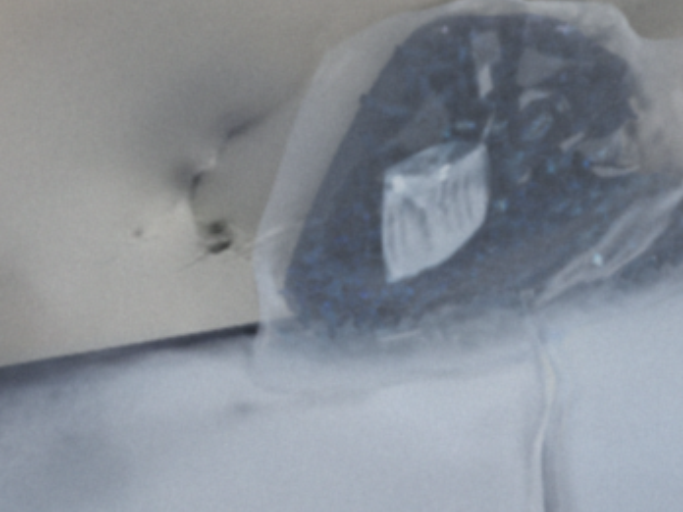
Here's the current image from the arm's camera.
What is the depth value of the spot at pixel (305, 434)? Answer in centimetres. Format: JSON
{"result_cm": 40.2}
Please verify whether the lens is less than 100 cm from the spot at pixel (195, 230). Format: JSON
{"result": true}
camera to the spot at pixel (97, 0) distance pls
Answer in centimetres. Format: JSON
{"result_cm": 33.9}
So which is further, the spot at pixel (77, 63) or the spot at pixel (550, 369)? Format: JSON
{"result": "spot at pixel (550, 369)"}
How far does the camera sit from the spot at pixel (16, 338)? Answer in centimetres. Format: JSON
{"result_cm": 42.2}
